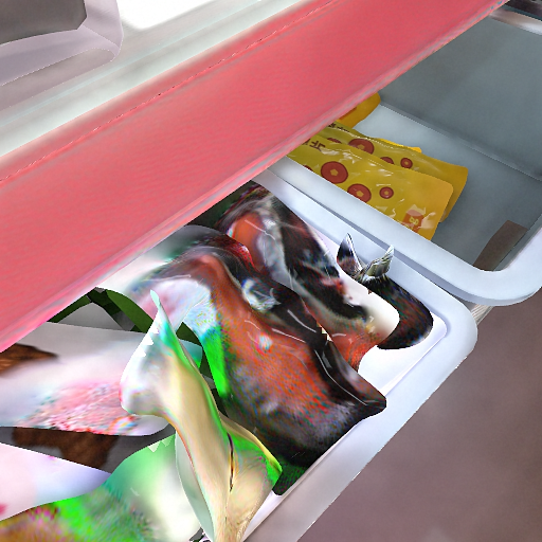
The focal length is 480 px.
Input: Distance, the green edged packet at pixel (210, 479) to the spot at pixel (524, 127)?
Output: 0.414 m
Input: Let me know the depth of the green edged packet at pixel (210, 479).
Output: 0.165 m
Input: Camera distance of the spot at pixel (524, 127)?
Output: 0.432 m
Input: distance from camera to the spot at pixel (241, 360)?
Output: 0.225 m
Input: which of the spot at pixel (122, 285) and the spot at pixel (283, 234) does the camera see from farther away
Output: the spot at pixel (283, 234)
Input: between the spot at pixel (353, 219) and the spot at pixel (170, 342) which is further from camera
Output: the spot at pixel (353, 219)
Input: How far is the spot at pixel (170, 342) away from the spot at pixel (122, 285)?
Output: 0.052 m
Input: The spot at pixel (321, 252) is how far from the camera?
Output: 0.260 m
